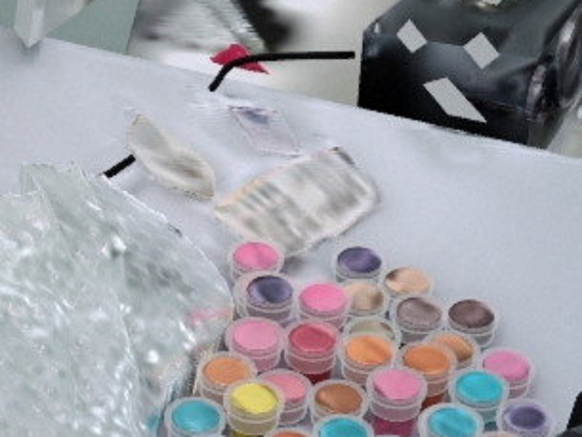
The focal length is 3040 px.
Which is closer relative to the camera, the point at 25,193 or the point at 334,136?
the point at 25,193

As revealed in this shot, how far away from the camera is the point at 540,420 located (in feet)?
4.100

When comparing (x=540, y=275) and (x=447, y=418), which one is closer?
(x=447, y=418)

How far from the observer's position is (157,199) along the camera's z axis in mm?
1380

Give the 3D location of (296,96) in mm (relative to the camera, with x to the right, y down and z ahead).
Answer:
(3, -58, 1454)

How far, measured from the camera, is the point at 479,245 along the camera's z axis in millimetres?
1365

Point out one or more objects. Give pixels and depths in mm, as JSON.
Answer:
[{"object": "small paint pot", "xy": [382, 350], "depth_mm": 1265}, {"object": "clear bubble wrap bag", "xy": [33, 420], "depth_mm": 1176}]

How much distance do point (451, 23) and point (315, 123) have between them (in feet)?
0.270

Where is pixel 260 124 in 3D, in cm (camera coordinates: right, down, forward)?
(-1.4, -4.4, 142.7)

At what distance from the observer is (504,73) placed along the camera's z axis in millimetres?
1449

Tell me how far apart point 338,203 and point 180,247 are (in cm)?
9.9

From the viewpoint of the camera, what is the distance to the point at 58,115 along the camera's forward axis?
4.692ft

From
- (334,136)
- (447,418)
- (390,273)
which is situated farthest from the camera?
(334,136)

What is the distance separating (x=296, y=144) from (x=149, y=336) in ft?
0.633

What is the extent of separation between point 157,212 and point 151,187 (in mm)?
63

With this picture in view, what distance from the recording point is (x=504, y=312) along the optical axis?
52.25 inches

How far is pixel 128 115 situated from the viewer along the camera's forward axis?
1433 mm

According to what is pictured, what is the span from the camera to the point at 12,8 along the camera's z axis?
6.703 ft
